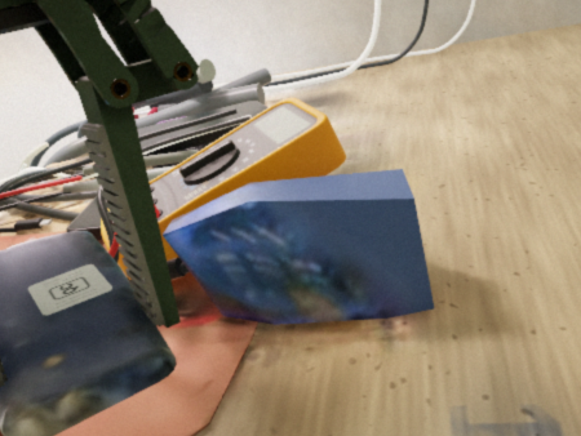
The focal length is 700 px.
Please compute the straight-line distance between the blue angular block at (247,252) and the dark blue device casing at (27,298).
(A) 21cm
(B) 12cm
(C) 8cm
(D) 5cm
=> B
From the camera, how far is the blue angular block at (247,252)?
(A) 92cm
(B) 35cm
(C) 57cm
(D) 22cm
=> B
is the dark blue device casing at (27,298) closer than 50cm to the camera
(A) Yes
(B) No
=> A
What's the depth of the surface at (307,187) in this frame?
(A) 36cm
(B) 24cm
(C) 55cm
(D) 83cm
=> A
